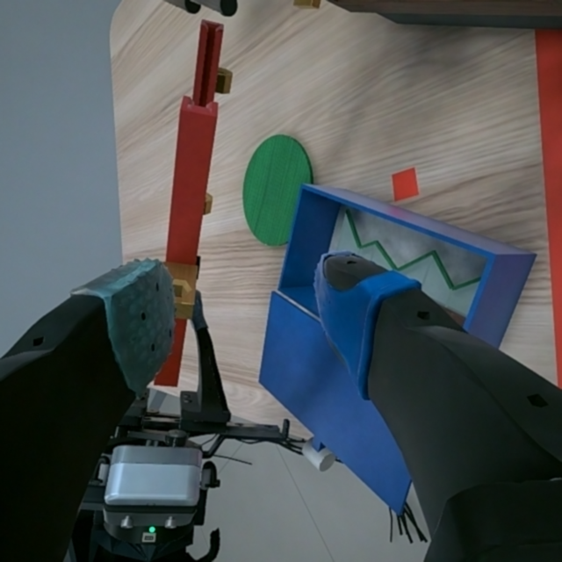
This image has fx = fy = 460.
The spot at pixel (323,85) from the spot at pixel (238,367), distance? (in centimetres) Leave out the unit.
29.6

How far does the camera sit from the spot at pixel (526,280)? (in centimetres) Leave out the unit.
26.5

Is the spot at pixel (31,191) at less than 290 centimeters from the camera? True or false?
true

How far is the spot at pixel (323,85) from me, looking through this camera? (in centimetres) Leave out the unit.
38.7

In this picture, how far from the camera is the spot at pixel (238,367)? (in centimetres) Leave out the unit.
50.5

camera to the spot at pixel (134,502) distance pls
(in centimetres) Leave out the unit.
20.8

